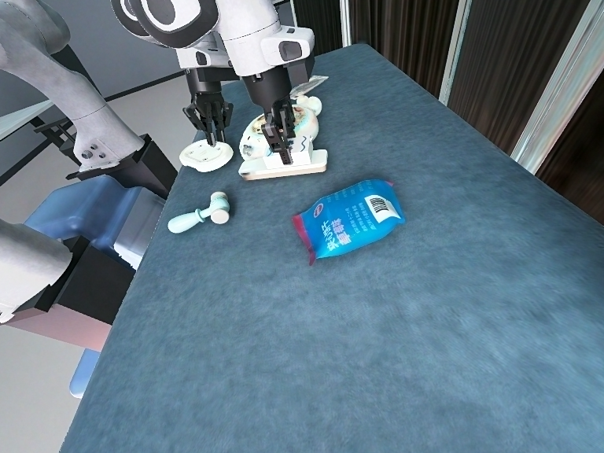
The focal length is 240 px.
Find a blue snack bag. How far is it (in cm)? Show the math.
Location: (335, 218)
Opposite edges: (301, 238), (397, 199)
Apparent span = sqrt((397 - 301)**2 + (238 - 199)**2) = 104 px
Physical span ~ 15.8 cm
Depth = focal length * physical span / apparent span = 240 * 15.8 / 104 = 36.5 cm
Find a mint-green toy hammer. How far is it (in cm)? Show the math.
Location: (177, 226)
Opposite edges: (175, 217), (229, 205)
Apparent span = sqrt((229 - 175)**2 + (217 - 205)**2) = 55 px
Physical span ~ 11.0 cm
Depth = focal length * physical span / apparent span = 240 * 11.0 / 55 = 48.0 cm
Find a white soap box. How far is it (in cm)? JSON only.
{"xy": [301, 151], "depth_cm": 46.2}
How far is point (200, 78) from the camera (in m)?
0.50
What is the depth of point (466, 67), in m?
0.67
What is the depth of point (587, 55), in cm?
32.2
